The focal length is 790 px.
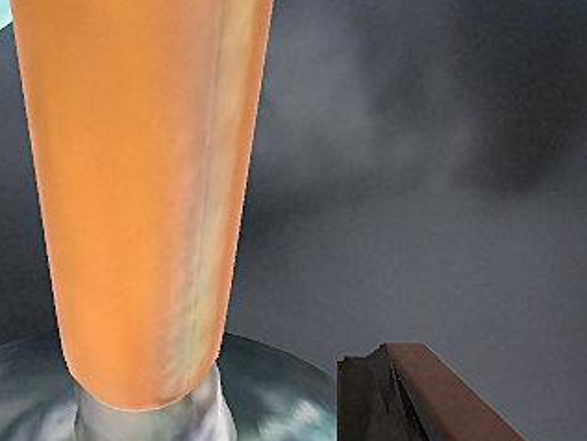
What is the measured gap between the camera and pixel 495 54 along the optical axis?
0.595 feet

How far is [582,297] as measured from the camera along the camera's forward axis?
215mm

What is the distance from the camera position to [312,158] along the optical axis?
18.5cm

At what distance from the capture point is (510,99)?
0.187m

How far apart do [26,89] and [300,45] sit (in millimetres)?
103

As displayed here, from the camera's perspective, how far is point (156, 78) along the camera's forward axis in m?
0.068

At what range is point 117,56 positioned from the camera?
0.066 m

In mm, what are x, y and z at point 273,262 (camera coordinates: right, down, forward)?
(-6, 10, 195)

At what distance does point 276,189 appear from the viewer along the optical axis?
18.7cm

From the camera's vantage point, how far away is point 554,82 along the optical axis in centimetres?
18.7

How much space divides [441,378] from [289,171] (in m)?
0.121

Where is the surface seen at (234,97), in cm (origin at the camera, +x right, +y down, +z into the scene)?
(-0.6, -1.1, 7.6)

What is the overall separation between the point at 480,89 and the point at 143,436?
4.32 inches

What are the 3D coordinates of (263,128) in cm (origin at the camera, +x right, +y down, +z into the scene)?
(-0.7, -2.0, 17.9)

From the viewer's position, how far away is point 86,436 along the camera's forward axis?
0.127m
